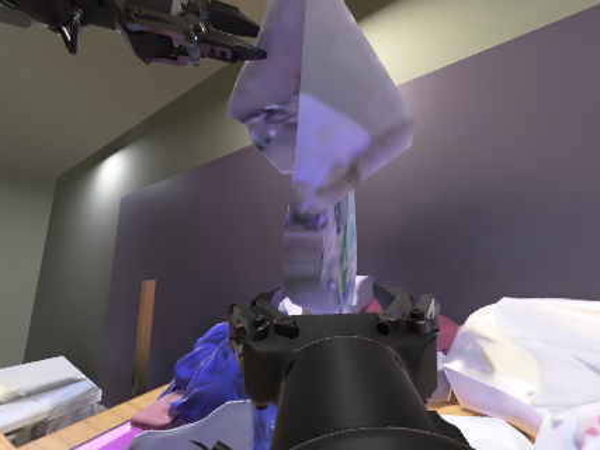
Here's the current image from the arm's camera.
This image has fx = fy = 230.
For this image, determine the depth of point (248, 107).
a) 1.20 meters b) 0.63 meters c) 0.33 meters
c)
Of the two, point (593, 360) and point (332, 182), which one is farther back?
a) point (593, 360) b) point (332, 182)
a)
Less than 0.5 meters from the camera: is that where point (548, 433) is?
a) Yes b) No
a)
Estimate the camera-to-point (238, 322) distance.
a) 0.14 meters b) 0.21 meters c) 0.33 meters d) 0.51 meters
a)
